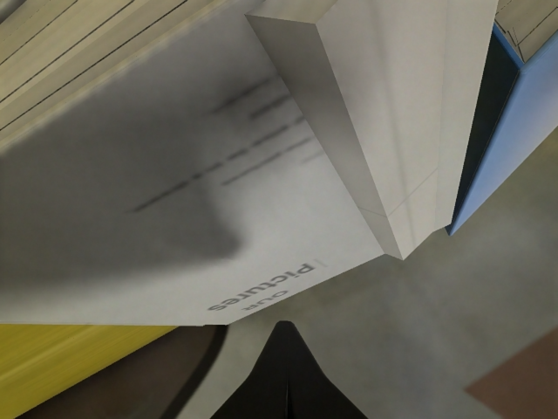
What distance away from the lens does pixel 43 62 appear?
6.2 centimetres

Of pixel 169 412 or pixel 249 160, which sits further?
pixel 169 412

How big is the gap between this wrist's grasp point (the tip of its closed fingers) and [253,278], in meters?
0.054

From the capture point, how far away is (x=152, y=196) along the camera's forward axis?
0.265 feet

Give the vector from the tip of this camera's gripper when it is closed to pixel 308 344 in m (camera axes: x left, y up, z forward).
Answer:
(-0.017, -0.049, 0.134)

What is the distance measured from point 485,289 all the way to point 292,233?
178mm

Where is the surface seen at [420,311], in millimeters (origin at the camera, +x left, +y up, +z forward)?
(-90, -65, 246)

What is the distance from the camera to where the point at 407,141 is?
0.300 feet

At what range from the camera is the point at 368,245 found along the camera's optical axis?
7.21 inches

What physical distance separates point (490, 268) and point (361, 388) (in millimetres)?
116

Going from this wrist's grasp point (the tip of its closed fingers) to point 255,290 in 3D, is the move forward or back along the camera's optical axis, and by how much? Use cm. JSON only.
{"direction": "forward", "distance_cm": 7.1}

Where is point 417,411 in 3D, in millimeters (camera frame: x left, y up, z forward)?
(-77, -112, 215)

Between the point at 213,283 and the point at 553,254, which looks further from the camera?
the point at 553,254

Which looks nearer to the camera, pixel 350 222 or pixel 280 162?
pixel 280 162

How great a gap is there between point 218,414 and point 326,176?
2.42 inches

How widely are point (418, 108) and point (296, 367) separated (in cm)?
6.0

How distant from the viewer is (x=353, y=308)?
0.254 m

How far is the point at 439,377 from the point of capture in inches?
8.80

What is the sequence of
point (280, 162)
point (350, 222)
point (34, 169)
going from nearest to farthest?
point (34, 169), point (280, 162), point (350, 222)

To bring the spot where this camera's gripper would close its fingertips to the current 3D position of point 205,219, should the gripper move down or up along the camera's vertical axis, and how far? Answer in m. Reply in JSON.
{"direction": "up", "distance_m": 0.035}

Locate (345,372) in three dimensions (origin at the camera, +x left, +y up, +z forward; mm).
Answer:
(-40, -98, 233)

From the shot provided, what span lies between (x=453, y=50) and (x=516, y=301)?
0.221 metres

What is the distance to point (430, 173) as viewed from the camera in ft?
0.404

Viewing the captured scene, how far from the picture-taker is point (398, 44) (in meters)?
0.061

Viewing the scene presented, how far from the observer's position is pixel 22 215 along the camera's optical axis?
0.233 feet

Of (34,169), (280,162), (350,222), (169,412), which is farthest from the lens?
(169,412)

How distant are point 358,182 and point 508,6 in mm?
63
